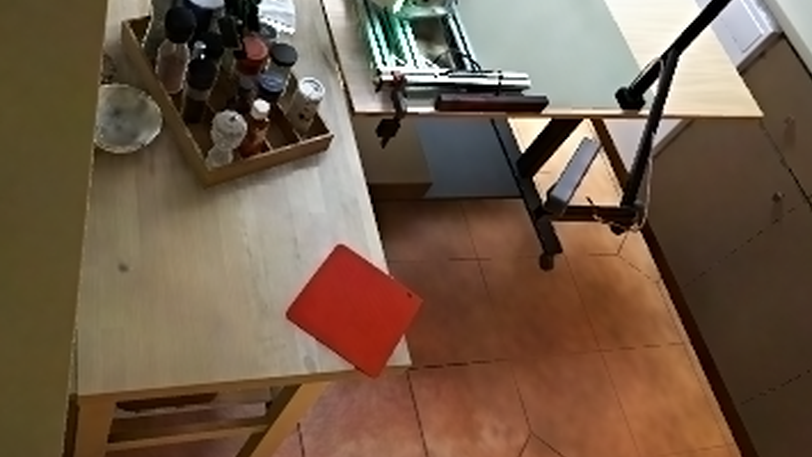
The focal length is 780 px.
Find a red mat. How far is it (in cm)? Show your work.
Pixel: (371, 318)
Edge pixels: (311, 278), (399, 340)
Size in pixels = sqrt((399 - 311)**2 + (340 - 278)**2) = 108 px
Physical size ~ 18.5 cm
Depth = focal length * physical size / size in pixels = 780 * 18.5 / 108 = 133.6 cm
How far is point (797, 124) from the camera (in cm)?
234.1
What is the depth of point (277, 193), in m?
1.421
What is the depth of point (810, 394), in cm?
231.0
